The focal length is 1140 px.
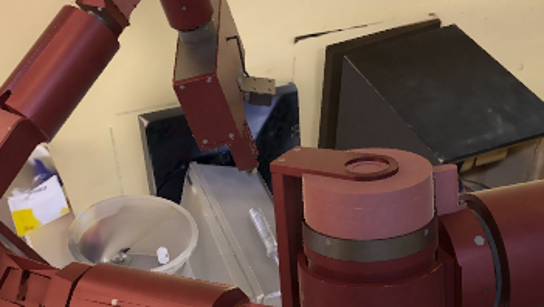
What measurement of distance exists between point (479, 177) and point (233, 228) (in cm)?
32.1

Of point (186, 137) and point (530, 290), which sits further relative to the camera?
point (186, 137)

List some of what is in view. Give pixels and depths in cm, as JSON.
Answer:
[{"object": "clear screwdriver", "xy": [262, 228], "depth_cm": 130.2}]

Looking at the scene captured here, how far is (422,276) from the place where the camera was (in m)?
0.709

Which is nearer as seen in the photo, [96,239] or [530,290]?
[530,290]

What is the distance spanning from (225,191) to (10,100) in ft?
1.609

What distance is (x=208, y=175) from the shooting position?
1.406 meters

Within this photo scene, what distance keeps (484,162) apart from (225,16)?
0.347 metres

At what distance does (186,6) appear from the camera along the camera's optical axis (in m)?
1.083

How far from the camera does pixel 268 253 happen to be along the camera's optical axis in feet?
4.173

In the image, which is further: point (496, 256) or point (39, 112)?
point (39, 112)

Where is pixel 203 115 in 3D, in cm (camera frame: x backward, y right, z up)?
(-109.1, -6.5, 3.6)

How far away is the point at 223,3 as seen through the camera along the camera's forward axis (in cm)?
117.7

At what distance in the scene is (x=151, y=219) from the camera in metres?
1.388

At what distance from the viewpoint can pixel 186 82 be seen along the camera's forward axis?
106.8 cm

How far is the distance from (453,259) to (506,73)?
2.052ft

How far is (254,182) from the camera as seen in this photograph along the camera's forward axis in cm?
141.2

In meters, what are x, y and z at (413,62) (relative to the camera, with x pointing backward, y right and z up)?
(-1.321, 0.165, 0.106)
